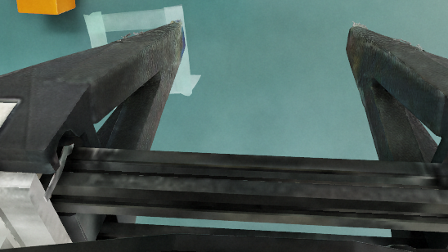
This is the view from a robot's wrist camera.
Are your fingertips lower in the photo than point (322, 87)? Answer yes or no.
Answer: No.
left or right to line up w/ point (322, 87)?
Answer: Right.
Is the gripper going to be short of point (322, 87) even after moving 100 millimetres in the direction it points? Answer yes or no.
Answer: No.
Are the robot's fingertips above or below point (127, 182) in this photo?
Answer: Above.
